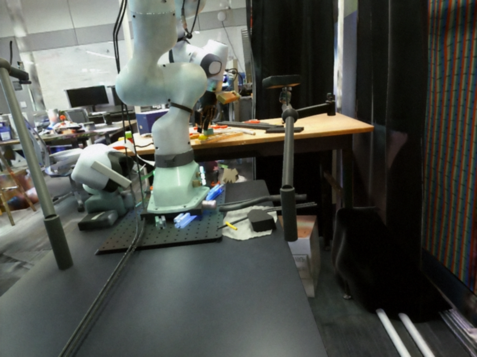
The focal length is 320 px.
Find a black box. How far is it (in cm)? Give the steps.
Pixel: (265, 219)
Opposite edges: (249, 224), (272, 216)
Span in pixels = sqrt((272 - 249)**2 + (224 - 216)**2) = 24 px
True span ~ 5.9 cm
Distance from the camera = focal length * true span / span in pixels = 320 * 5.9 / 24 = 78.7 cm
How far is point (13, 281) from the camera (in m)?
2.094
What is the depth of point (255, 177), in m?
2.044
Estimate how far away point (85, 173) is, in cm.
87.6
